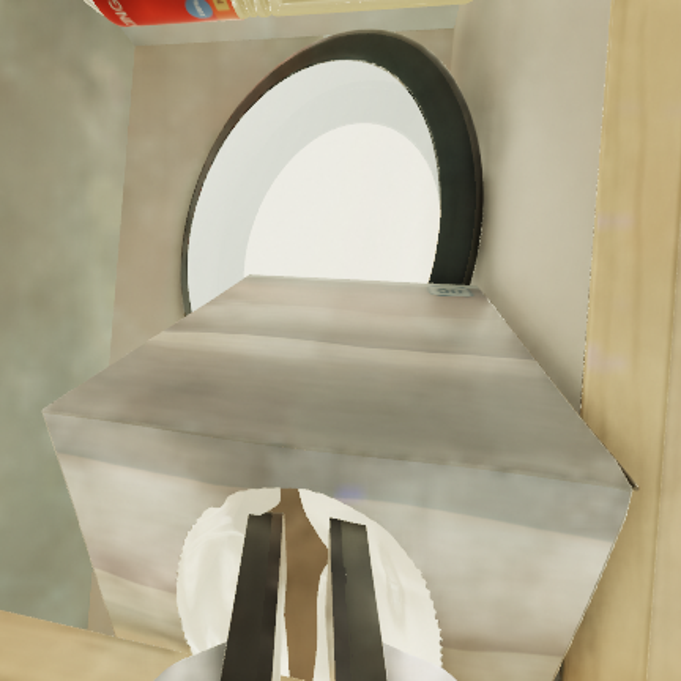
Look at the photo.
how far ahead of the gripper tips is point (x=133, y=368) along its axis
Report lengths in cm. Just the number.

2.7

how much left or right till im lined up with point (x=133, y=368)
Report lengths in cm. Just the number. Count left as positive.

4.4

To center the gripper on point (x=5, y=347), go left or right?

left

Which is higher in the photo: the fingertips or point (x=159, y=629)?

the fingertips

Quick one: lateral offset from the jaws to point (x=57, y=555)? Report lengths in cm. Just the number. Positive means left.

24.1

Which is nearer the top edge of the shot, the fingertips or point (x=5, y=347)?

point (x=5, y=347)

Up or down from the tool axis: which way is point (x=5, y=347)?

down

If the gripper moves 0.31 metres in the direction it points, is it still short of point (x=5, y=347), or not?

no

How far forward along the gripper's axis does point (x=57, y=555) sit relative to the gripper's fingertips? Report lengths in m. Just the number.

0.193

